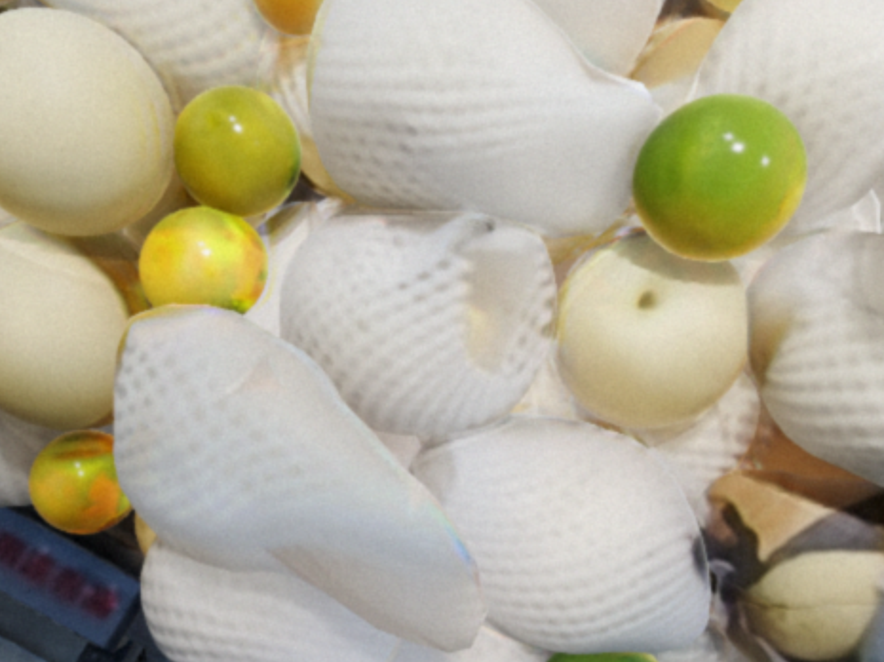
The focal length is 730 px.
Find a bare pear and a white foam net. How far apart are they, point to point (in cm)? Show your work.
Bare pear: pixel (50, 75), depth ≈ 24.7 cm
White foam net: pixel (263, 425), depth ≈ 22.8 cm
Difference in the image plane ≈ 14.0 cm
Depth difference = 24.7 − 22.8 = 1.9 cm
Straight-line distance = √(difference in the image plane² + depth difference²) = √(14.0² + 1.9²) = 14.1 cm
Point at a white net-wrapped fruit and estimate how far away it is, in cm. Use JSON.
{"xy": [519, 143], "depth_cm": 24.2}
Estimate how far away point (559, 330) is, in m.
0.30
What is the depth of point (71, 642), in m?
0.48
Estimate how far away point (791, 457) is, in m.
0.33
